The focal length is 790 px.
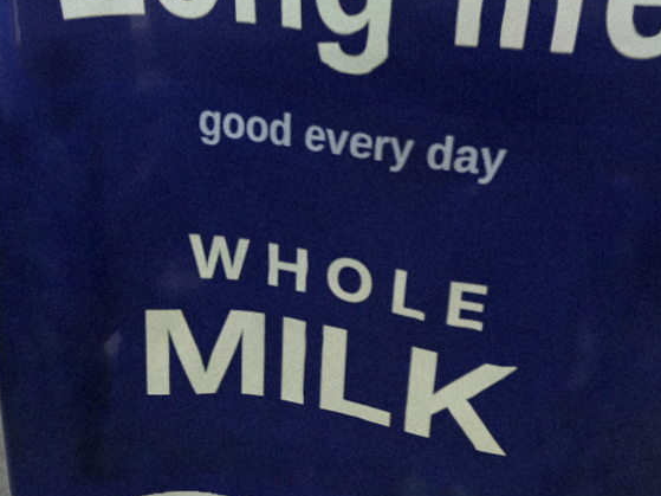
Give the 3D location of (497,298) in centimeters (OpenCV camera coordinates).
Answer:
(1.4, 0.4, 6.7)

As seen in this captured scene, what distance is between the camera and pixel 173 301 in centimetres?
7.6

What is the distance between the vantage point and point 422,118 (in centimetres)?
6.2

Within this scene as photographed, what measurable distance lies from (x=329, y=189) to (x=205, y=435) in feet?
0.101

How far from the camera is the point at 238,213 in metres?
0.073

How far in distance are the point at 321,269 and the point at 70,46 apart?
0.029m

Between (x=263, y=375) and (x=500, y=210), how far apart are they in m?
0.030

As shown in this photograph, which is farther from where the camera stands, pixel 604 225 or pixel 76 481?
pixel 76 481

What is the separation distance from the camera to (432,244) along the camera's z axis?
0.067m

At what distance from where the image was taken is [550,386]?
0.069 metres

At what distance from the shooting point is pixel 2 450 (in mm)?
258

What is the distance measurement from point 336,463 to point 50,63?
0.153ft

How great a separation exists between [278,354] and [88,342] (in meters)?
0.019

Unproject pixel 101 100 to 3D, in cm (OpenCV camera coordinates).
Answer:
(-2.0, -1.3, 6.8)

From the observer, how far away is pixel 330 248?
71 millimetres

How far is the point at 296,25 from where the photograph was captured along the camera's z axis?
0.203 ft

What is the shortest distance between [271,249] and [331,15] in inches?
0.90

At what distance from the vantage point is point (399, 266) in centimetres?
6.9

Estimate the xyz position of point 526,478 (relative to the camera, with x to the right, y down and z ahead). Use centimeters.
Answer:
(1.8, 2.1, 7.3)
